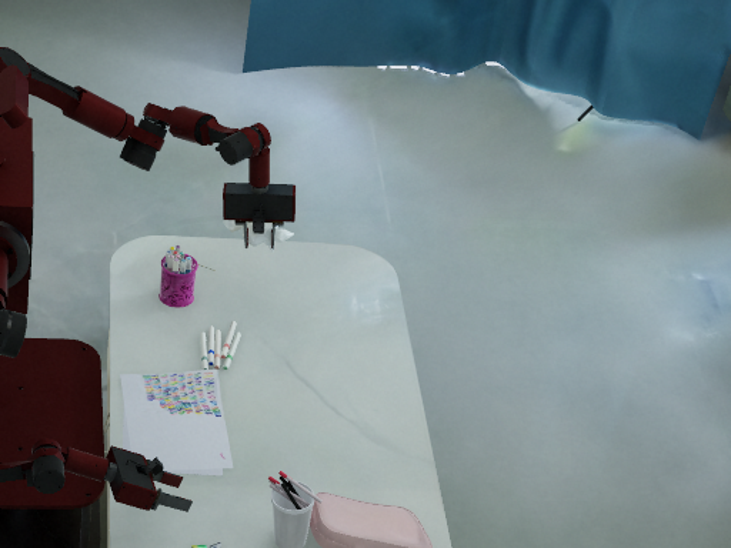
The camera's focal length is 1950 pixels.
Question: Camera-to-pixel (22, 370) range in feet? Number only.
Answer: 14.5

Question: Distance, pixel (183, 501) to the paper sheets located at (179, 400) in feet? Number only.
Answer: 1.5

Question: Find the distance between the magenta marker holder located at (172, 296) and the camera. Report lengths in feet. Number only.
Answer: 14.8

